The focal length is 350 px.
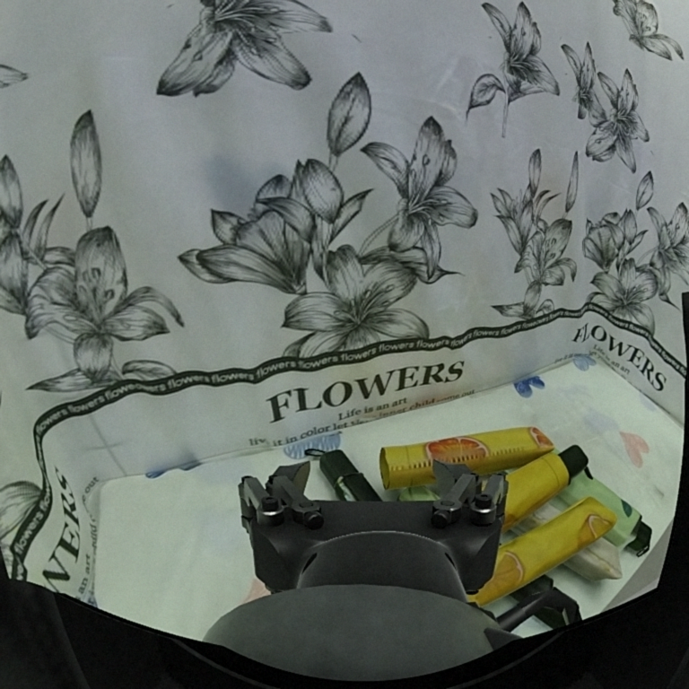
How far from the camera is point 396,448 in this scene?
14.16 inches

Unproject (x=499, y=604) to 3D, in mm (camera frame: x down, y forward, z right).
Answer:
(279, 276, 166)

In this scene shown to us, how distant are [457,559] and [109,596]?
40.3 centimetres

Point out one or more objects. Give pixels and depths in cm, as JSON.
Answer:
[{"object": "black umbrella", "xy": [349, 483], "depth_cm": 38.5}, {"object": "yellow sleeve", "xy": [543, 554], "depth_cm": 24.2}]

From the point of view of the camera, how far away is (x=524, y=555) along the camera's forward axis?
24.7 cm

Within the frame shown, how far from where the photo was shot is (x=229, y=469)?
437 mm

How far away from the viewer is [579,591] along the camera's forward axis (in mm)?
267

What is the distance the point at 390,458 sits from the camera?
34.6cm

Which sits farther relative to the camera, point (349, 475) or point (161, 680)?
point (349, 475)

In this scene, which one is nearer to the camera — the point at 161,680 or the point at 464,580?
the point at 161,680

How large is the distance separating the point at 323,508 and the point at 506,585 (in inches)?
8.99

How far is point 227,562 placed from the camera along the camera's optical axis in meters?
0.323

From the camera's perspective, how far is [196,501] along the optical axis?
388 millimetres

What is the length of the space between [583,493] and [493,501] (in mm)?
364

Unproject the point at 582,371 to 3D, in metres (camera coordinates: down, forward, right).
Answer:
(0.059, 0.635, 0.517)

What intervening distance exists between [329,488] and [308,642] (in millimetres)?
416

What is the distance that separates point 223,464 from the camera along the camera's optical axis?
17.47 inches
